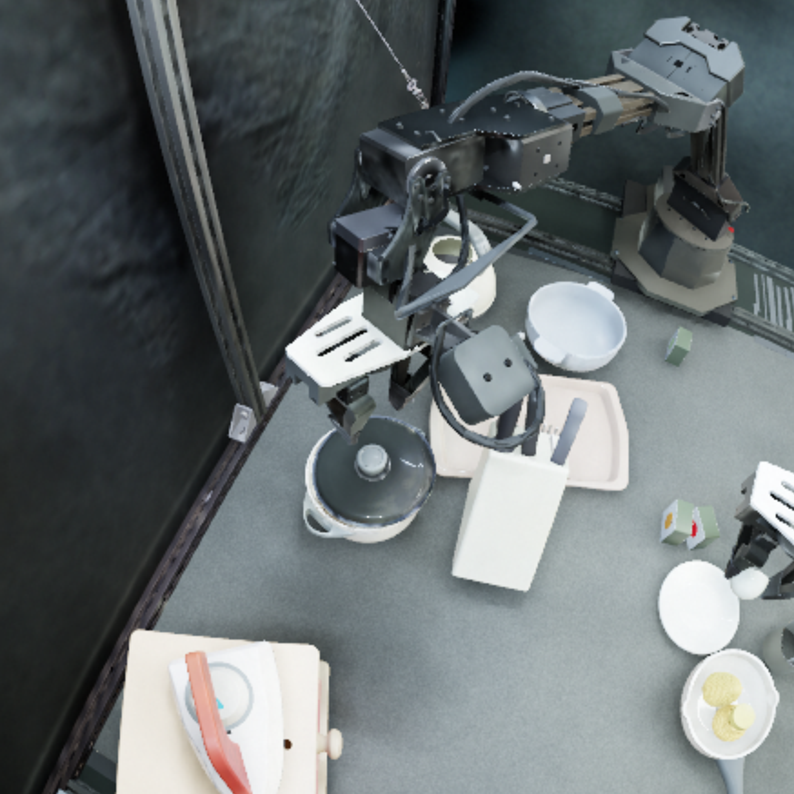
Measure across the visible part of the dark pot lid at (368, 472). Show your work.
Real size ≈ 11.3 cm
Edge pixels: (312, 472), (435, 472)
Size in pixels = 435 - 312 = 123 px
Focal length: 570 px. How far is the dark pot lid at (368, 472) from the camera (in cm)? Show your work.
Distance = focal length × real size / size in pixels = 570 × 11.3 / 123 = 52.4 cm
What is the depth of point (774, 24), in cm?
54.8
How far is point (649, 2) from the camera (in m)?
0.598
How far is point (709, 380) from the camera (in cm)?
67.3
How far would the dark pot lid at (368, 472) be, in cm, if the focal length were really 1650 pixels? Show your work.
Distance = focal length × real size / size in pixels = 1650 × 11.3 / 123 = 151.6 cm
